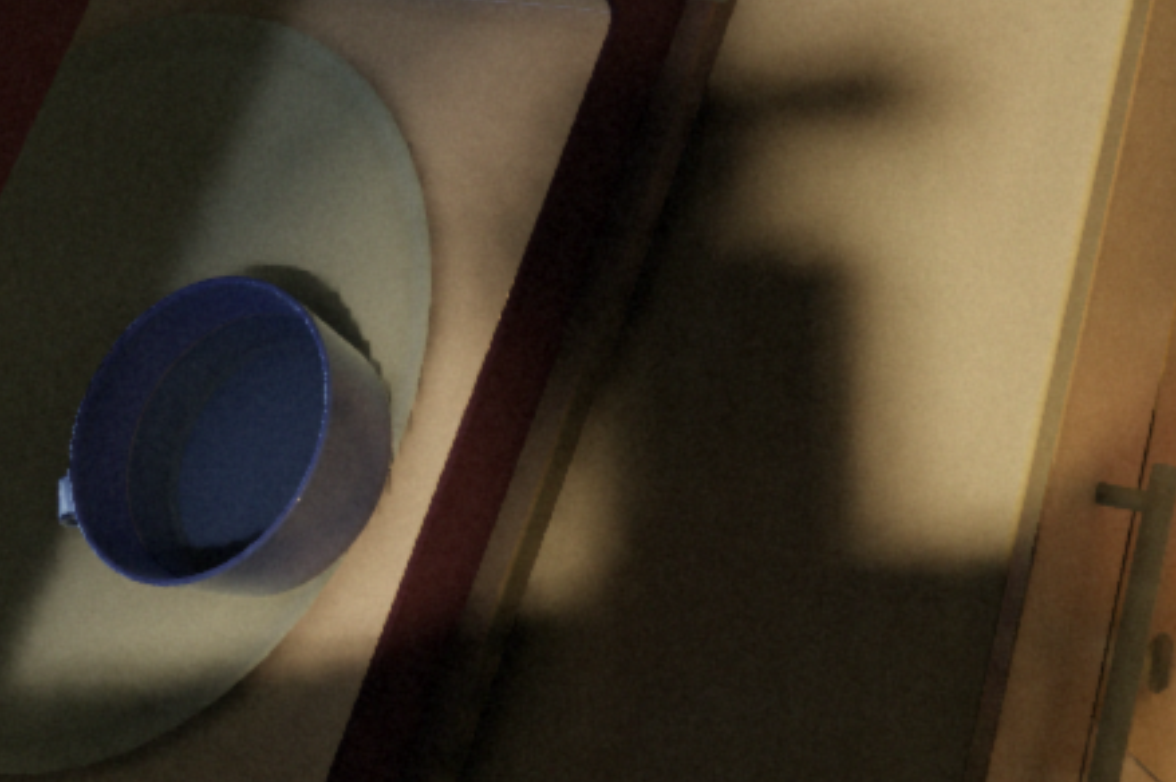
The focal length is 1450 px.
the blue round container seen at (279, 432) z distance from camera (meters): 0.50
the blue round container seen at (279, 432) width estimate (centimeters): 11
